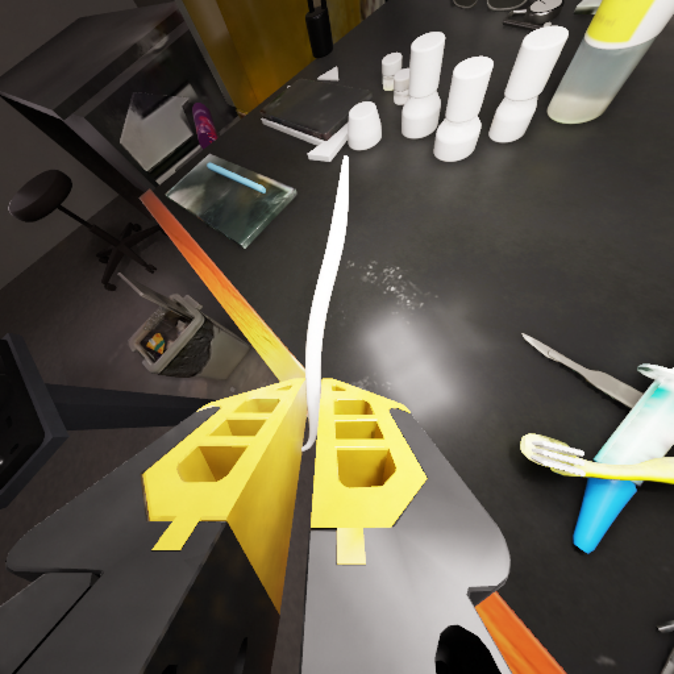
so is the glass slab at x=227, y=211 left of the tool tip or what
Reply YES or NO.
YES

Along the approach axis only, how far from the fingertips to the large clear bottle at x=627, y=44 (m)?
The large clear bottle at x=627, y=44 is 0.178 meters ahead.

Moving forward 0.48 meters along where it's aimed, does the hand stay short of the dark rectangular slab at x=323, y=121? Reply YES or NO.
NO

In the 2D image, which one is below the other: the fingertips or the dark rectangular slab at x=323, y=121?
In the 2D image, the fingertips are below the dark rectangular slab at x=323, y=121.

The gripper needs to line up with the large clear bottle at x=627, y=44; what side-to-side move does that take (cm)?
Just about 22.6 centimeters to the right.

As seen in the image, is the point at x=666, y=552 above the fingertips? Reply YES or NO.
NO.

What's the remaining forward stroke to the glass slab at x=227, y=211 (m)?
0.244 meters more.

